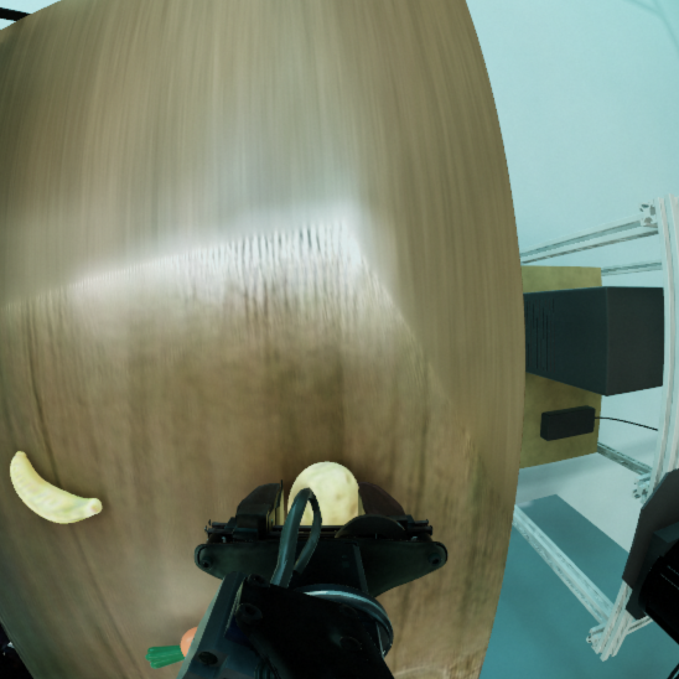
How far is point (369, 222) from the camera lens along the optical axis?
0.199m

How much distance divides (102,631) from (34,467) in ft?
0.485

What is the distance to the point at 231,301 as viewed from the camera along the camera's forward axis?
0.198 m

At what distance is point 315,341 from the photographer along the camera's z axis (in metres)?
0.201

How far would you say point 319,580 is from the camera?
0.108m

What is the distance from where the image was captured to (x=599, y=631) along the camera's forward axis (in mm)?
277

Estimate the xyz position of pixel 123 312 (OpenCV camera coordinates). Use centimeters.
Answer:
(-12.0, -1.5, 19.5)

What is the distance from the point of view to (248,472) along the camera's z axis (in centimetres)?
20.4

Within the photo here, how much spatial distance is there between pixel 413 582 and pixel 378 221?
0.722 ft

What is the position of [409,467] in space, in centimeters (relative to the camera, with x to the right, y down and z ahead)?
(4.0, 7.1, 20.9)

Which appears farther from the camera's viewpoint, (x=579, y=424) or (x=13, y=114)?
(x=579, y=424)

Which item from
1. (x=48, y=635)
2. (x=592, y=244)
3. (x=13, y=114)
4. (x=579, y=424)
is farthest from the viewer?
(x=579, y=424)

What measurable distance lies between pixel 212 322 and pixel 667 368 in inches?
13.26

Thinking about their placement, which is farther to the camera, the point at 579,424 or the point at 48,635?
the point at 579,424

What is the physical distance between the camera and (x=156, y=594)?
207mm

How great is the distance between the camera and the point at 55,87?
0.181 meters

